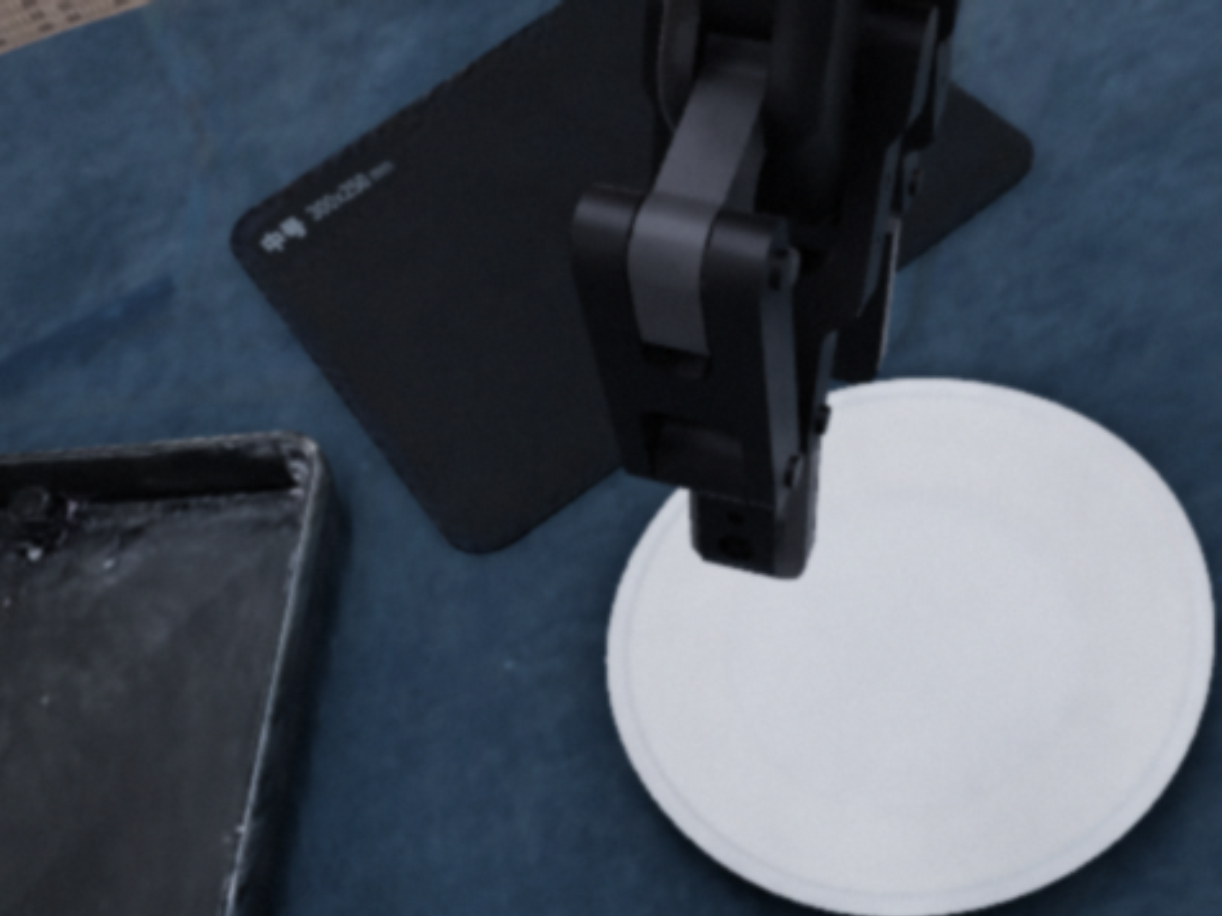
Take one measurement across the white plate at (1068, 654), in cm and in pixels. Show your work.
Actual size ~ 20.8 cm
Opposite edges: (666, 812), (1172, 492)
Size in pixels = sqrt((1172 - 666)**2 + (812 - 492)**2) = 599 px
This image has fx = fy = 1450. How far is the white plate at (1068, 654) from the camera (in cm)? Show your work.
Distance = focal length * actual size / size in pixels = 1450 * 20.8 / 599 = 50.4 cm
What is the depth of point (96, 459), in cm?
60.0
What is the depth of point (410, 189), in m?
0.677
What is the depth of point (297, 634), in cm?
54.3
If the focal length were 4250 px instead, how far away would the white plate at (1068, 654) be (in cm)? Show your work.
Distance = focal length * actual size / size in pixels = 4250 * 20.8 / 599 = 147.6 cm
